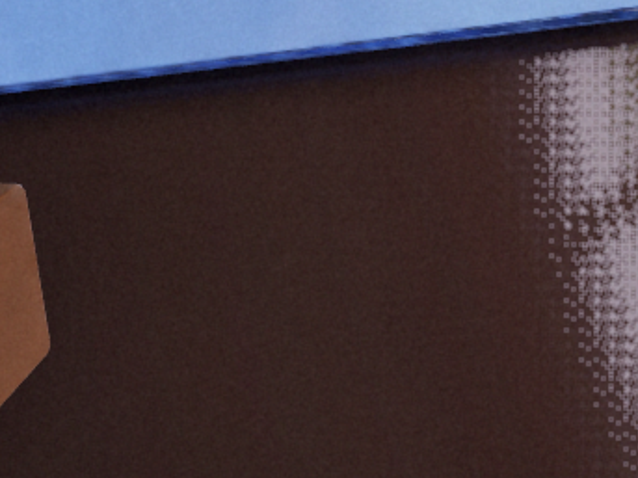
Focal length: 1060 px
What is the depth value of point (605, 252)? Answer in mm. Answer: 180 mm
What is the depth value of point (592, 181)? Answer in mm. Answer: 187 mm
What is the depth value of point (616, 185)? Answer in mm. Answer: 188 mm
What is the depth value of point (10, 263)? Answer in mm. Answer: 85 mm
